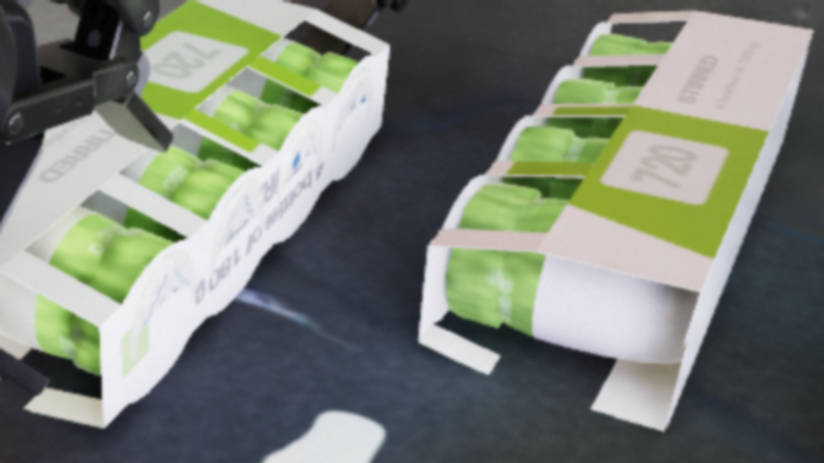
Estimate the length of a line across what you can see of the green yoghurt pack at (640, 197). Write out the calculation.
Real size ≈ 10.5 cm
Edge pixels: (505, 143), (743, 239)
Apparent size = √((743 − 505)² + (239 − 143)²) = 257 px
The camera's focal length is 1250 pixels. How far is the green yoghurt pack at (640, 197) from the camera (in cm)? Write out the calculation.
Distance from the camera = focal length × real size ÷ apparent size = 1250 × 10.5 ÷ 257 = 51.1 cm
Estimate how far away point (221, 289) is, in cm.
50.0
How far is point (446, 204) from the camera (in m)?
0.584
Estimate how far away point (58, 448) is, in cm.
43.7
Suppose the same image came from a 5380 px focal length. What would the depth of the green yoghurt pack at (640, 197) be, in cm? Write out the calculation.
Distance from the camera = focal length × real size ÷ apparent size = 5380 × 10.5 ÷ 257 = 219.8 cm
